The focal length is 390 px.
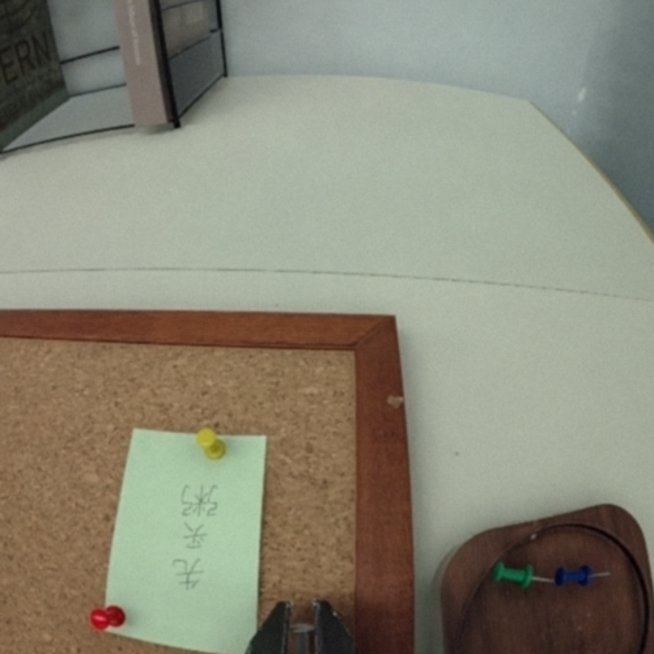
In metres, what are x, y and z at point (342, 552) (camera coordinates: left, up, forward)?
(-0.005, -0.071, 0.110)

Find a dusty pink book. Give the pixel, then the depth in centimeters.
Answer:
[137, 17], 24.3 centimeters

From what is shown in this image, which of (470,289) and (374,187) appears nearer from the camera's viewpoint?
(470,289)

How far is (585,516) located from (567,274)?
0.157 m

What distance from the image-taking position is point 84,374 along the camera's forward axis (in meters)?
0.147

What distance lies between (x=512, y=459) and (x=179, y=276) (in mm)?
189

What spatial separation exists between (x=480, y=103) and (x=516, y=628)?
1.682 feet

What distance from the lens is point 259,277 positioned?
0.206 metres

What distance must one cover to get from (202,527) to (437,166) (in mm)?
295

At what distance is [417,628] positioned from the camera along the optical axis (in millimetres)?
104

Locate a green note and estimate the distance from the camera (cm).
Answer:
[170,559], 10.4 cm

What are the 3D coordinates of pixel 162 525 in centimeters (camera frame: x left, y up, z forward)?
(5.4, -6.6, 11.1)

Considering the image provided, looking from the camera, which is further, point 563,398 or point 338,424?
point 563,398

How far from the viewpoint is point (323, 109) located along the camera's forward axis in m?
0.366

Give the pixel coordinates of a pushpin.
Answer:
[301, 629]

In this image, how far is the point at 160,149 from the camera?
0.310m

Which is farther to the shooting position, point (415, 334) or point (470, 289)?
point (470, 289)

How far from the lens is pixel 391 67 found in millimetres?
455

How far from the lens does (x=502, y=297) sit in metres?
0.202

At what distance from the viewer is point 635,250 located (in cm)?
24.2
